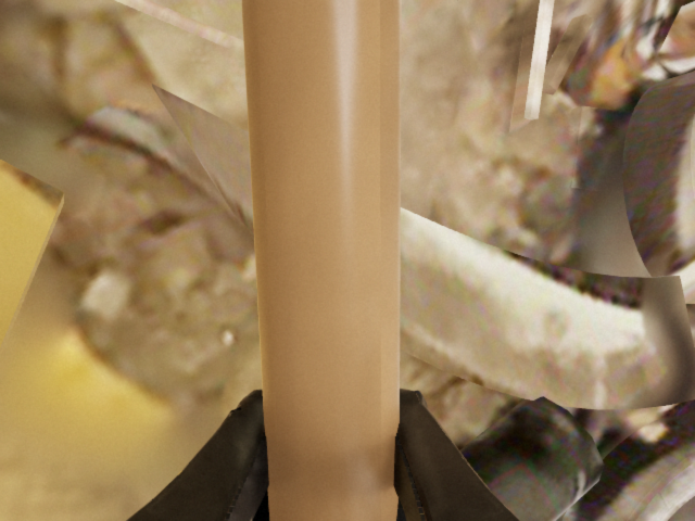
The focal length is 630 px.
In terms of distance from the camera, does the point at (238, 191) exceed the thin off-white stick near (542, 21)? Answer yes or no.
no

The point at (194, 509) nearer to the lens than the point at (39, 241)? Answer yes or no.
yes

Is the separation between the point at (337, 239) and the camera under 5.3 in? Answer yes or no.
yes

